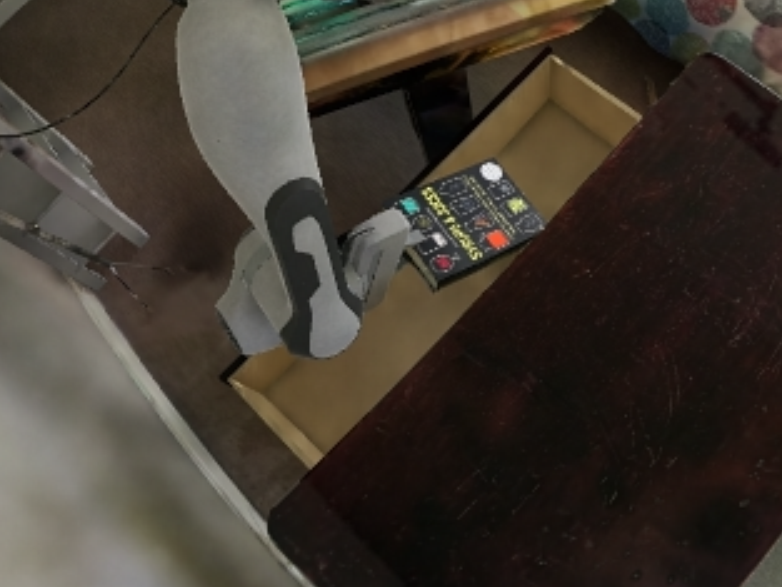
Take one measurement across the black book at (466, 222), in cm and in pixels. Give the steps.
True size ≈ 15.3 cm
Opposite edges: (444, 177), (489, 267)
Size in the image = √((489 − 444)² + (267 − 177)²) = 101 px
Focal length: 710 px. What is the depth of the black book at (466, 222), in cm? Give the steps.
Depth = focal length × true size ÷ size in the image = 710 × 15.3 ÷ 101 = 107.6 cm
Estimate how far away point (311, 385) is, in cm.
116.8
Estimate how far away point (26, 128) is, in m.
1.639
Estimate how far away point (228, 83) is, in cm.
54.8
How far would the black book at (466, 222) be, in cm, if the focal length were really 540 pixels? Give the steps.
Depth = focal length × true size ÷ size in the image = 540 × 15.3 ÷ 101 = 81.8 cm
